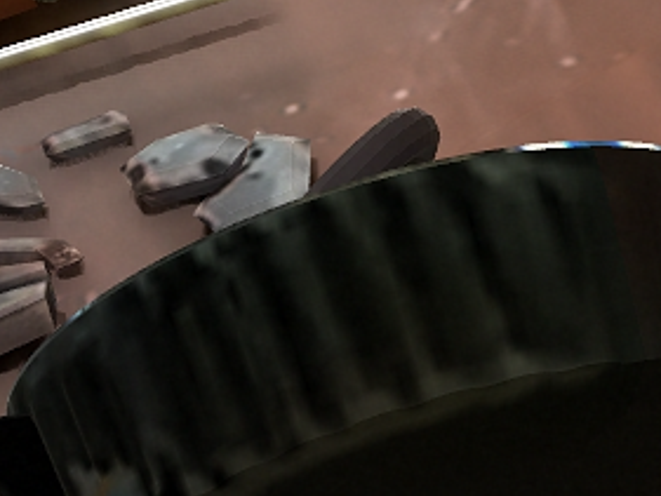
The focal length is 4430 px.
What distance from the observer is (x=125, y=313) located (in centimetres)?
66.9

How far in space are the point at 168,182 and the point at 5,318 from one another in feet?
0.183

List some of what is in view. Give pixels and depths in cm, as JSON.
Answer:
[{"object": "black ribbed disc", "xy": [553, 450], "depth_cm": 67.3}, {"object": "gray shard", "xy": [203, 165], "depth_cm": 90.3}]

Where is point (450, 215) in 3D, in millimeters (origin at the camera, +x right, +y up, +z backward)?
(18, 5, -659)

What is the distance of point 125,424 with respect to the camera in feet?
2.202

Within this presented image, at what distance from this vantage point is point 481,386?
65.2cm

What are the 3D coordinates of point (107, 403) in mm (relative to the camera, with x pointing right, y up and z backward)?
(-34, -24, -673)

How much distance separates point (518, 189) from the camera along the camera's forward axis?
66.3 cm

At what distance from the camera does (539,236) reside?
2.171 feet

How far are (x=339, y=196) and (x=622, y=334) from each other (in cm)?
4.7

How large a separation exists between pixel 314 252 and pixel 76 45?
0.301 m

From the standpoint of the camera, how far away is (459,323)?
65.5 centimetres

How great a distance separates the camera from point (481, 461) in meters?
0.668

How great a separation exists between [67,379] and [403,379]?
57 millimetres

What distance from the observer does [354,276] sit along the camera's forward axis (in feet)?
2.152
